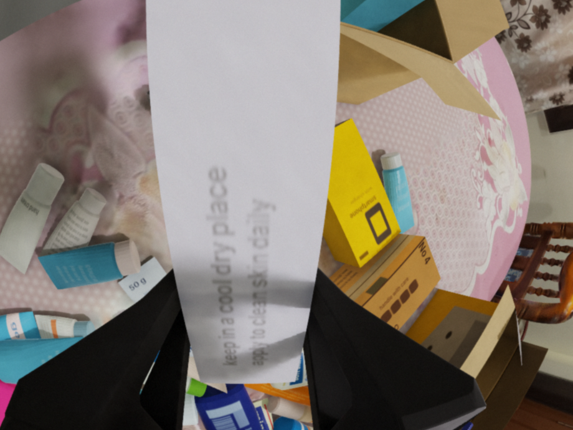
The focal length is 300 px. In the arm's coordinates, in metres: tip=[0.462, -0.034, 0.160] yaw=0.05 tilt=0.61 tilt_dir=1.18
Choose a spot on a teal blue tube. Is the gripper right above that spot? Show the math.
Teal blue tube: pixel (65, 265)
Spot straight below the gripper: (212, 244)
Offset right in the image: about -0.141 m
Offset up in the image: about -0.048 m
Image right, in the arm's axes = (cos(yaw), sin(yaw)) = (cos(0.05), sin(0.05)) = (0.999, 0.050)
Image up, in the arm's axes = (-sin(yaw), cos(yaw)) = (-0.050, 0.999)
Move = offset right * image right + offset up * image up = -0.141 * (0.999, 0.050) + (-0.048) * (-0.050, 0.999) = (-0.138, -0.055) m
Goal = tip + move = (0.462, -0.034) + (-0.138, -0.055) = (0.324, -0.089) m
Distance to move = sqrt((-0.138)^2 + (-0.055)^2) = 0.149 m
Lined up (within 0.02 m)? 0.149 >= 0.02, so no
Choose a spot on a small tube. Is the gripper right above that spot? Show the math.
Small tube: pixel (14, 321)
Spot straight below the gripper: (212, 244)
Offset right in the image: about -0.227 m
Offset up in the image: about -0.127 m
Image right, in the arm's axes = (cos(yaw), sin(yaw)) = (cos(0.05), sin(0.05)) = (0.999, 0.050)
Image up, in the arm's axes = (-sin(yaw), cos(yaw)) = (-0.050, 0.999)
Move = offset right * image right + offset up * image up = -0.227 * (0.999, 0.050) + (-0.127) * (-0.050, 0.999) = (-0.220, -0.138) m
Goal = tip + move = (0.462, -0.034) + (-0.220, -0.138) = (0.242, -0.172) m
Distance to move = sqrt((-0.220)^2 + (-0.138)^2) = 0.260 m
Lined up (within 0.02 m)? 0.260 >= 0.02, so no
